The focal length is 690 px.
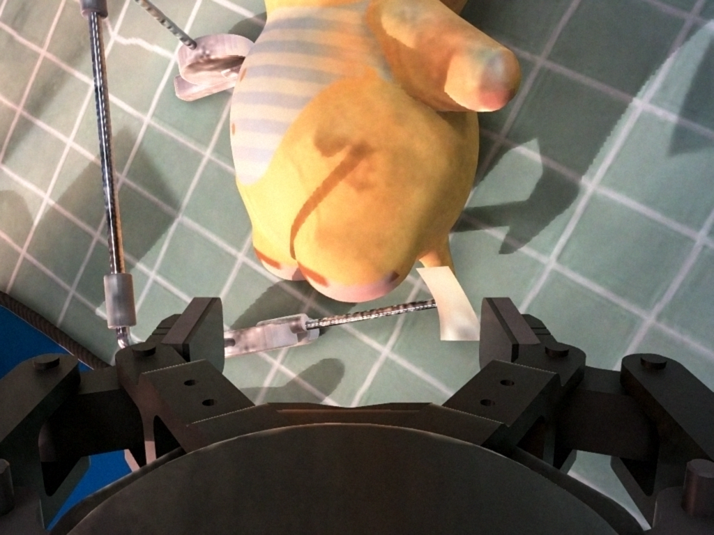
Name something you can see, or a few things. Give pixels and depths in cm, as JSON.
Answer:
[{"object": "yellow plush toy", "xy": [383, 198], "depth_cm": 23.2}]

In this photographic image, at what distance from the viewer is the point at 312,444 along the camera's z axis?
0.062m

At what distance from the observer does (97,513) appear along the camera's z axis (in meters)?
0.066

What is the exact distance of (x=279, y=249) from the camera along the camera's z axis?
11.68 inches

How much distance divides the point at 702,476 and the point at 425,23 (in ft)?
0.571

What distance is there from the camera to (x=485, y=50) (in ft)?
0.715

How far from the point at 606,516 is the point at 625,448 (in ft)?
0.170

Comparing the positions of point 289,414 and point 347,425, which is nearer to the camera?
point 347,425

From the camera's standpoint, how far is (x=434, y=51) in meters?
0.227

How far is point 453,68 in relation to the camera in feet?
0.728

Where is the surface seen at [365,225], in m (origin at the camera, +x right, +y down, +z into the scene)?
(0.003, -0.014, 0.232)

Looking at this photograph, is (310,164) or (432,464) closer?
(432,464)

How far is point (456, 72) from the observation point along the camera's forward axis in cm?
22.1

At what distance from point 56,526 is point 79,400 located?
0.158 ft

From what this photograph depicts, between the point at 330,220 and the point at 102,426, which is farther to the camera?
the point at 330,220

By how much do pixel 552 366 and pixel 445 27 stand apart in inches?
5.26

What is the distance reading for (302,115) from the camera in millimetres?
240

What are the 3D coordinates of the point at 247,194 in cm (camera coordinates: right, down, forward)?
(-4.3, -2.9, 27.3)
